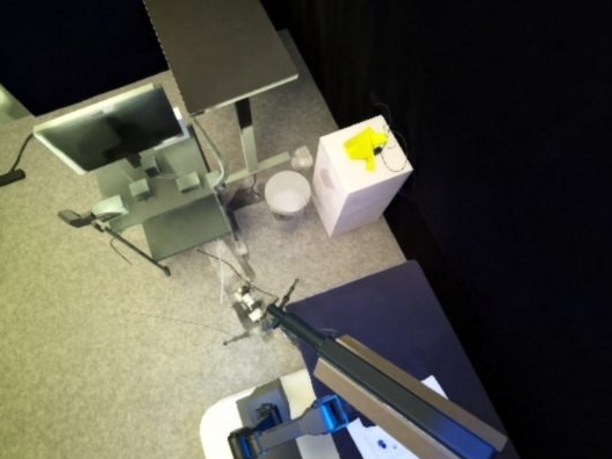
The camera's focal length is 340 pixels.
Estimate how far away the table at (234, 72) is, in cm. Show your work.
Physical size ≈ 60.0 cm
Edge pixels: (180, 94), (287, 52)
Apparent size = sqrt((287 - 180)^2 + (94 - 52)^2) = 115 px
Depth = focal length * physical size / apparent size = 340 * 60.0 / 115 = 177.4 cm
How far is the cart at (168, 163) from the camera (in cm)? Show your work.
Physical size ≈ 61.1 cm
Edge pixels: (101, 213), (207, 136)
Apparent size = sqrt((207 - 101)^2 + (213 - 136)^2) = 131 px
Depth = focal length * physical size / apparent size = 340 * 61.1 / 131 = 158.6 cm
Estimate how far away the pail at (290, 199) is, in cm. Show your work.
Physical size ≈ 25.4 cm
Edge pixels: (269, 207), (309, 193)
Apparent size = sqrt((309 - 269)^2 + (207 - 193)^2) = 42 px
Depth = focal length * physical size / apparent size = 340 * 25.4 / 42 = 205.6 cm
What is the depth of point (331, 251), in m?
2.350
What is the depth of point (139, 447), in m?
2.082
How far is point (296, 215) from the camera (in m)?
2.091
